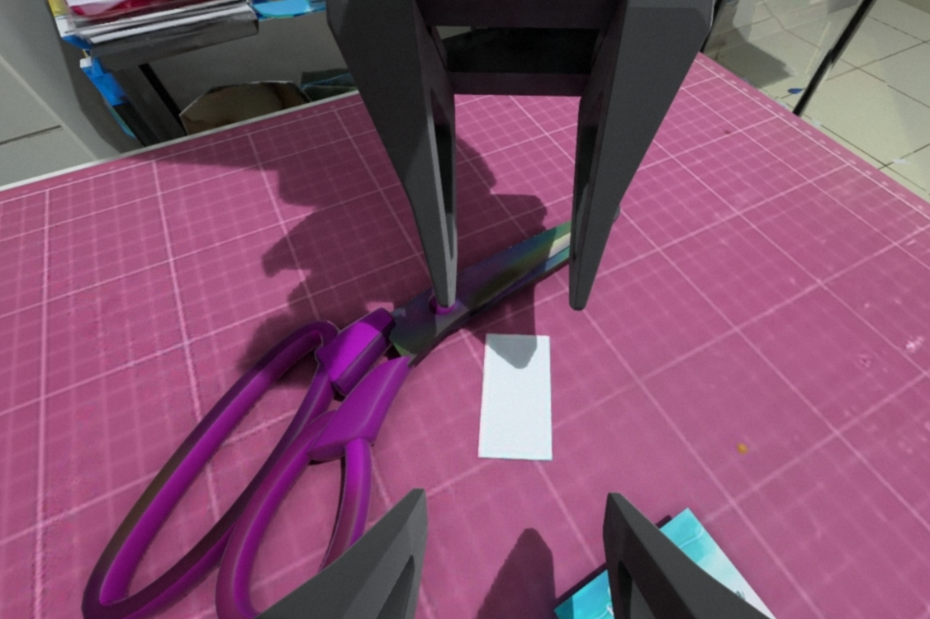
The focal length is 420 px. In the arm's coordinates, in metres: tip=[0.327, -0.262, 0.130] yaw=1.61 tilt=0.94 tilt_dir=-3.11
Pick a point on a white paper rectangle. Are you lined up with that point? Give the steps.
White paper rectangle: at (504, 431)
Going straight down, the gripper lands at: (513, 526)
Error right in the picture: about -0.004 m
Error up in the picture: about 0.031 m
Picture right, in the arm's axes = (cos(yaw), sin(yaw)) = (cos(1.61), sin(1.61)) = (-0.039, 0.999)
Picture up, in the arm's axes = (-sin(yaw), cos(yaw)) = (-0.999, -0.039)
Move = error right * picture right + error up * picture up = -0.004 * (-0.039, 0.999) + 0.031 * (-0.999, -0.039) = (-0.031, -0.005) m
Goal = tip + move = (0.327, -0.262) + (-0.031, -0.005) = (0.296, -0.267) m
Length of the move = sqrt((-0.031)^2 + (-0.005)^2) = 0.031 m
Lined up (within 0.02 m)? 0.031 >= 0.02, so no
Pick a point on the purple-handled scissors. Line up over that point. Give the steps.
Purple-handled scissors: at (424, 329)
Going straight down, the gripper lands at: (513, 526)
Error right in the picture: about -0.035 m
Error up in the picture: about 0.068 m
Picture right, in the arm's axes = (cos(yaw), sin(yaw)) = (cos(1.61), sin(1.61)) = (-0.039, 0.999)
Picture up, in the arm's axes = (-sin(yaw), cos(yaw)) = (-0.999, -0.039)
Move = error right * picture right + error up * picture up = -0.035 * (-0.039, 0.999) + 0.068 * (-0.999, -0.039) = (-0.067, -0.038) m
Goal = tip + move = (0.327, -0.262) + (-0.067, -0.038) = (0.260, -0.300) m
Length of the move = sqrt((-0.067)^2 + (-0.038)^2) = 0.077 m
Lined up to begin with (within 0.02 m)? 0.077 >= 0.02, so no
